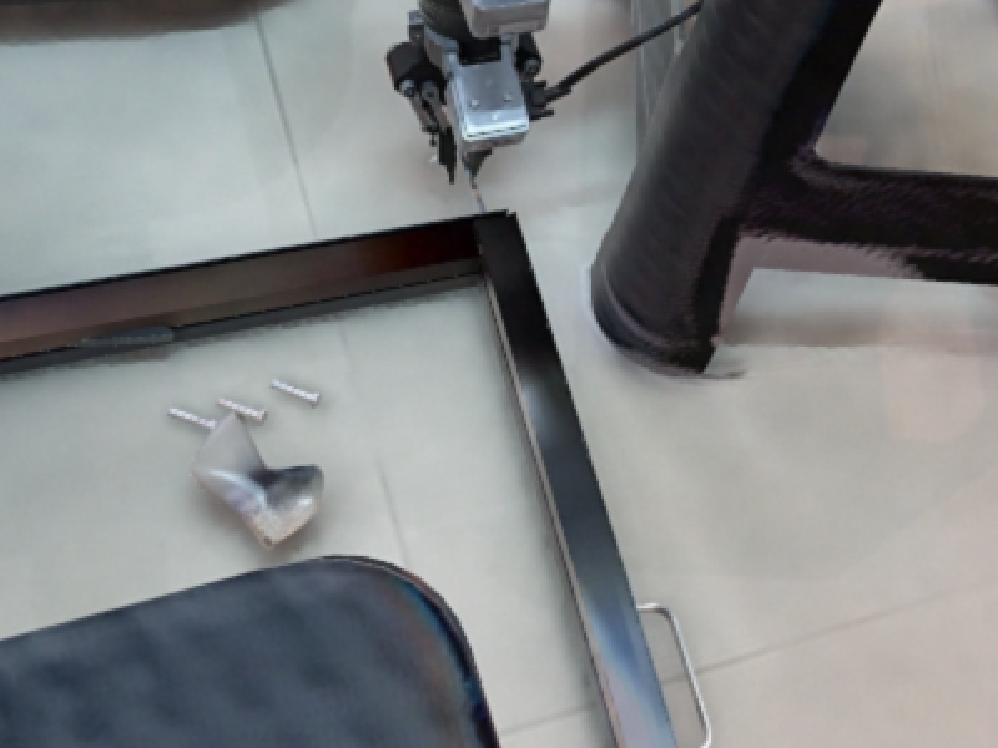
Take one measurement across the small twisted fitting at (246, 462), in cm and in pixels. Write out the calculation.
Real size ≈ 7.5 cm
Opposite edges: (212, 430), (307, 520)
Apparent size = sqrt((307 - 212)^2 + (520 - 430)^2) = 131 px
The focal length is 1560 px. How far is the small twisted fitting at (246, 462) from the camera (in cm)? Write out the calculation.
Distance = focal length * real size / apparent size = 1560 * 7.5 / 131 = 89.3 cm
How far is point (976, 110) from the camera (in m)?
1.190
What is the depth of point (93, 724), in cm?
35.8
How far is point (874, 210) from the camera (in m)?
0.899
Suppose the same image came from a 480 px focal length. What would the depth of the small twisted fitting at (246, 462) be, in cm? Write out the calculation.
Distance = focal length * real size / apparent size = 480 * 7.5 / 131 = 27.5 cm
